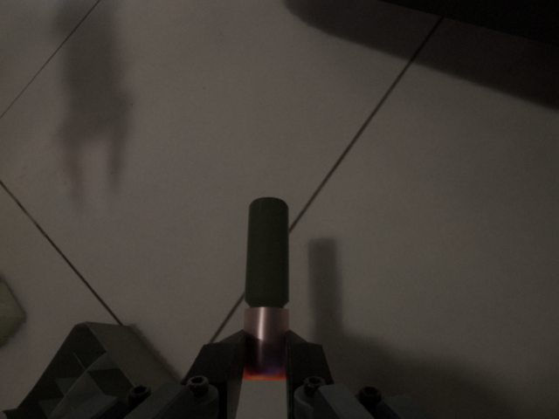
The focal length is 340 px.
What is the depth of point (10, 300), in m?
0.309
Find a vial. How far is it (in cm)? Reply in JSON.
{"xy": [267, 326], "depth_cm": 13.8}
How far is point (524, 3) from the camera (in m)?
0.166
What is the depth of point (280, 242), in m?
0.155
